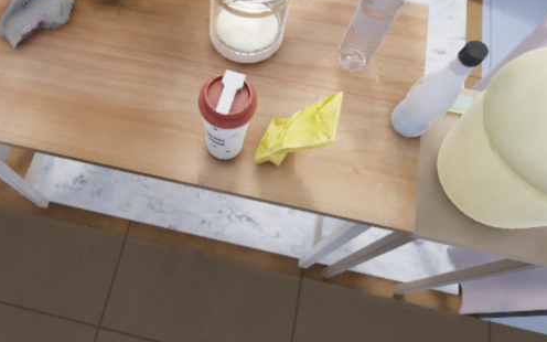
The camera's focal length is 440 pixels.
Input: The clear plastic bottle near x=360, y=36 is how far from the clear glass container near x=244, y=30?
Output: 19.9 centimetres
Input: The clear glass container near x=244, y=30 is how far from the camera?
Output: 75.7 centimetres
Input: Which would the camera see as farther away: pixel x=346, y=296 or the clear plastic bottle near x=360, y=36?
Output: pixel x=346, y=296
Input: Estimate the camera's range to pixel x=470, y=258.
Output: 143.4 centimetres
